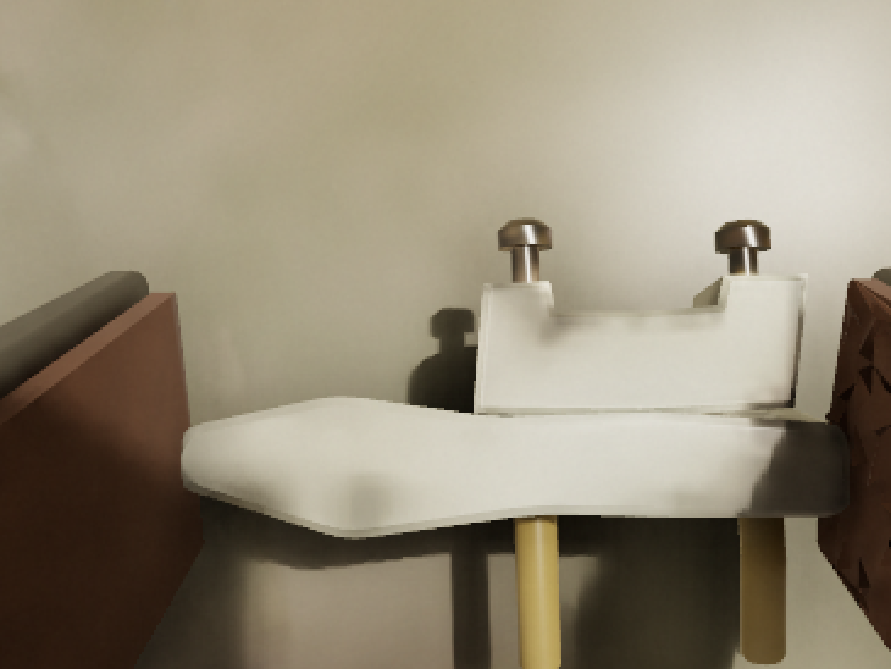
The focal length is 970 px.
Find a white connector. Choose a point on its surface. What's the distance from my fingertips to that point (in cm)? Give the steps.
Where the fingertips would meet: at (508, 417), depth ≈ 8.8 cm
White connector: at (694, 443), depth ≈ 8.2 cm
Ahead = object depth - fingertip depth = 8.2 - 8.8 = -0.6 cm
Right of the fingertips ≈ 1.6 cm
Down from the fingertips ≈ 0.2 cm
Total distance = √(ahead² + right² + down²) = √((-0.6)² + 1.6² + 0.2²) = 1.7 cm
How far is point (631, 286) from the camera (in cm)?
10.9
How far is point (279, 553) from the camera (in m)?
0.109
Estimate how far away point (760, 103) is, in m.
0.109
